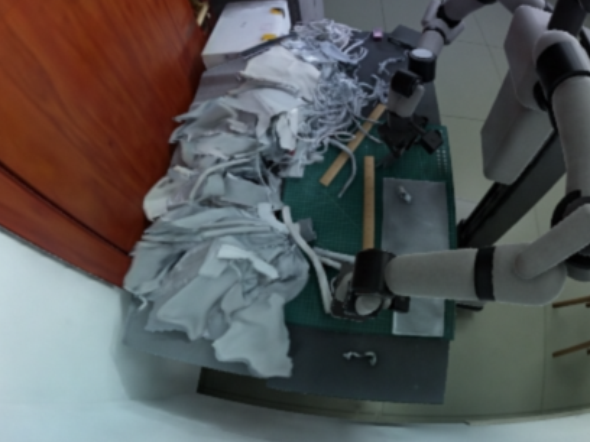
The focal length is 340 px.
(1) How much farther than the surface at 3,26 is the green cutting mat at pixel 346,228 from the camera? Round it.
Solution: about 0.47 m
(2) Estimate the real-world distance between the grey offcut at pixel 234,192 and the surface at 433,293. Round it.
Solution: about 0.59 m
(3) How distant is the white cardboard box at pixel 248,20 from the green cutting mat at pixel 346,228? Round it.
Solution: about 0.81 m
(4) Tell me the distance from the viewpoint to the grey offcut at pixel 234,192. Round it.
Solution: about 0.86 m
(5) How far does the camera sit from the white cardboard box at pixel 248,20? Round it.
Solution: about 1.06 m
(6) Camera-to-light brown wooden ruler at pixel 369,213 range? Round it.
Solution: about 0.83 m
